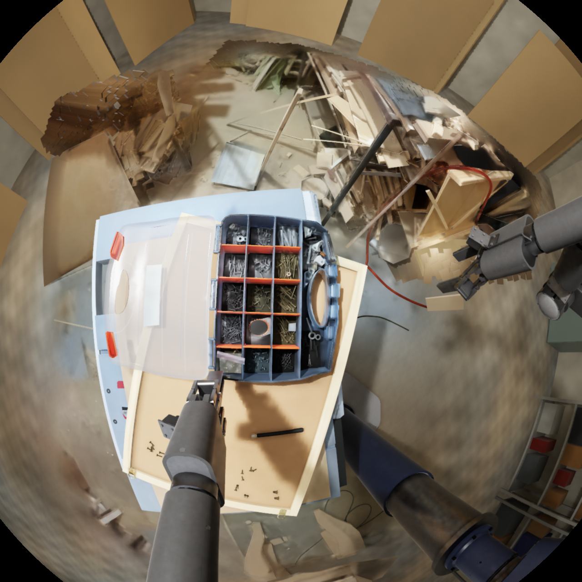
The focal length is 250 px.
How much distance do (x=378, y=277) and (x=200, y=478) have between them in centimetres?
137.7

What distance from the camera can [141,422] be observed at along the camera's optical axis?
0.411 meters

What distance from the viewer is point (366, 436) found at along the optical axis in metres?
0.839

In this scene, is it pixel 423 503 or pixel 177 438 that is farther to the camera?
pixel 423 503

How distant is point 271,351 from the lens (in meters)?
0.416

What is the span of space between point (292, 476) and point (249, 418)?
0.541 feet

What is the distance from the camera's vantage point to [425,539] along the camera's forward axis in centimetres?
31.2

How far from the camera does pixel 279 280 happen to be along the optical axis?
436 millimetres

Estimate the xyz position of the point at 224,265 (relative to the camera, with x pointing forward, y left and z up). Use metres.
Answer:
(0.468, 0.125, 0.049)

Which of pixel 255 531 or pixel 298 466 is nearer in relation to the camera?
pixel 298 466

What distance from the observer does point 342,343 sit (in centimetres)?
48.7

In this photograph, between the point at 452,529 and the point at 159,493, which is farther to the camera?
the point at 159,493

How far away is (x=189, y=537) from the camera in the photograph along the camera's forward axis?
0.103m

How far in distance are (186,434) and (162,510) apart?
0.074 meters

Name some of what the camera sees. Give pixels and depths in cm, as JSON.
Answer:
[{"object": "tan offcuts", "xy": [259, 564], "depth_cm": 100.8}, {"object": "long black bar", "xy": [387, 127], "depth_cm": 66.3}, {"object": "red hose", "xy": [475, 170], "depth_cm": 66.1}, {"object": "organizer box", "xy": [159, 318], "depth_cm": 42.9}]

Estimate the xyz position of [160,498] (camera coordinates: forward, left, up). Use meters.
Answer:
(0.412, 0.316, -0.501)

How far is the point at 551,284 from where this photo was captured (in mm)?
290

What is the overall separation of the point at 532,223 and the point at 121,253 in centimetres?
67.6
